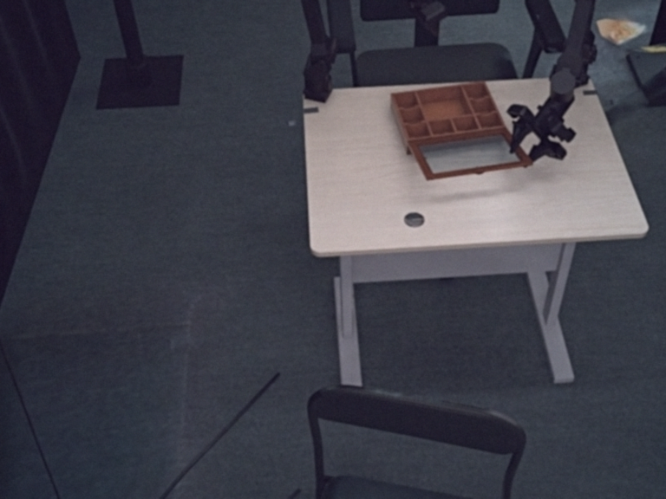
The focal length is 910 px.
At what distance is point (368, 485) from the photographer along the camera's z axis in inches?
76.91

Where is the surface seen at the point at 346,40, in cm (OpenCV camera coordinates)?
(3.7, -58.3, 253.5)

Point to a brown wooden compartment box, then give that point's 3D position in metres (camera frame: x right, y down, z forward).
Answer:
[438, 115], at (0.281, -0.357, 2.422)

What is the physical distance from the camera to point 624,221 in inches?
84.60

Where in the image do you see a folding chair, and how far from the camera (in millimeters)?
(331, 405), 1806 millimeters

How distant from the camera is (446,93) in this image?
2443mm

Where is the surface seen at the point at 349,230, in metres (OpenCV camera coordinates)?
(0.038, -0.046, 2.156)

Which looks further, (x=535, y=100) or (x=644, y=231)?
(x=535, y=100)

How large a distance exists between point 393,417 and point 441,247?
1.616 ft

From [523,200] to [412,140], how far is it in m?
0.32

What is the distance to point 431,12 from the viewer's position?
2.17 meters

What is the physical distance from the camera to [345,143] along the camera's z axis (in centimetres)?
236.2

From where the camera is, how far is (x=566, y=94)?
208.5cm

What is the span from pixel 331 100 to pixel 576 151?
666 mm

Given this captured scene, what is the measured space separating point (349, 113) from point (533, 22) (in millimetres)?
622

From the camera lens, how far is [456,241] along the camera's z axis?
2.12m

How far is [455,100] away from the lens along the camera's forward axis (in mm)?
2461

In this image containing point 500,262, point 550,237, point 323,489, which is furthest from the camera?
point 500,262

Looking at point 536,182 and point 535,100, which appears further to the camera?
point 535,100
